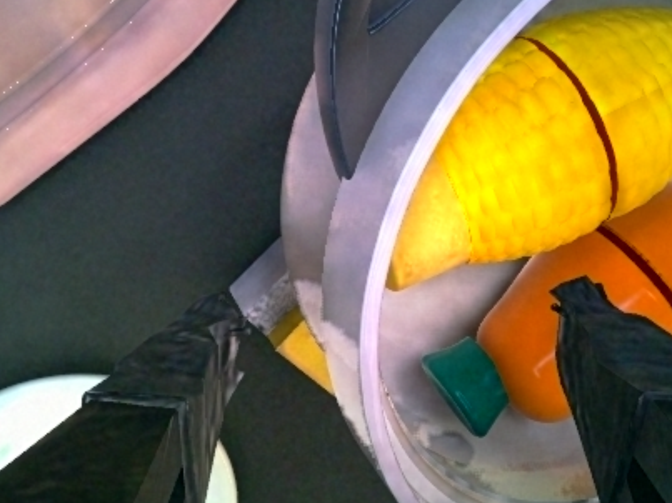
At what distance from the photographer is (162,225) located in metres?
0.274

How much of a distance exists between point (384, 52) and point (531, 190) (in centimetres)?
4.2

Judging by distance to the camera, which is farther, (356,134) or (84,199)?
(84,199)

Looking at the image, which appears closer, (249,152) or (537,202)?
(537,202)

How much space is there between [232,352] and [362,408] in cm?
2.0

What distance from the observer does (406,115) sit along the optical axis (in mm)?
123

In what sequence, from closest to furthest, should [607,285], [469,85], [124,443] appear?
[124,443]
[469,85]
[607,285]

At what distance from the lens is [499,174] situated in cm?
15.4

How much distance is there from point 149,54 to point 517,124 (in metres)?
0.123

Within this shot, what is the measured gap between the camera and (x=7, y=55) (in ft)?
0.797

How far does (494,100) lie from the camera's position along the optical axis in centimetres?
15.6

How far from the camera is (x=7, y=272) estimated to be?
0.867 ft

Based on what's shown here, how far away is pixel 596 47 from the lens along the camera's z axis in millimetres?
159

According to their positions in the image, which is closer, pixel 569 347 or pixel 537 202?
pixel 569 347

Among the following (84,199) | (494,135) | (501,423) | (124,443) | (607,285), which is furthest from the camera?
(84,199)

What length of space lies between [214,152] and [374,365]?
15.4 centimetres

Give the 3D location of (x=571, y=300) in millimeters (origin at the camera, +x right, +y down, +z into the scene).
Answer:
(31, 7, 125)

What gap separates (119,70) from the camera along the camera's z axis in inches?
9.60

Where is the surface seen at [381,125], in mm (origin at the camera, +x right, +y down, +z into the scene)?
(6, -17, 128)

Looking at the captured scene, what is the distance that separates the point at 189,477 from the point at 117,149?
16.6 centimetres

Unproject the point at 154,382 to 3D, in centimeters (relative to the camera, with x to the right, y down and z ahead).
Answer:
(-2.1, 1.5, 11.0)

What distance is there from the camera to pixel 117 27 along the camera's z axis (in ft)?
0.792

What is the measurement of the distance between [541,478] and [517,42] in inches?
3.30
